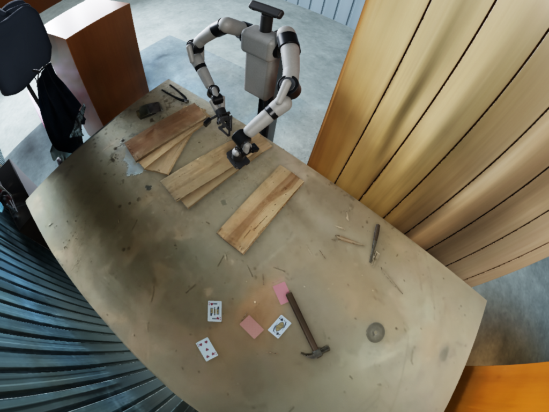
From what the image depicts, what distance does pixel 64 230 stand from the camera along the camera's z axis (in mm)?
1103

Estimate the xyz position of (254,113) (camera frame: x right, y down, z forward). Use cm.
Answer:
(-19.4, -91.6, 262.1)

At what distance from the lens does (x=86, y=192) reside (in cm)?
121.0

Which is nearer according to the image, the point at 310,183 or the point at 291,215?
the point at 291,215

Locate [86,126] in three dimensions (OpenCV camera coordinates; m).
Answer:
(-1.793, -0.758, 2.120)

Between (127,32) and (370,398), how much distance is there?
2565mm

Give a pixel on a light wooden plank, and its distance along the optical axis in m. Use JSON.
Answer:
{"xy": [257, 214], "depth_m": 1.261}

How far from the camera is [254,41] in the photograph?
1.122m

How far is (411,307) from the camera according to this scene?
45.11 inches

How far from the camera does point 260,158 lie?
4.644 ft

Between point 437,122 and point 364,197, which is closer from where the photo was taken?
point 437,122

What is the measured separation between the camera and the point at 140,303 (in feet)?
3.355

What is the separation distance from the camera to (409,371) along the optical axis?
1.003m

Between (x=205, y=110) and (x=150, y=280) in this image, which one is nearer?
(x=150, y=280)

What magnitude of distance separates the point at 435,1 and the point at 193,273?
4.260 feet

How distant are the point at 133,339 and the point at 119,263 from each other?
1.140 ft

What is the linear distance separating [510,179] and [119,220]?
1645mm

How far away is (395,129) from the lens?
93.4cm
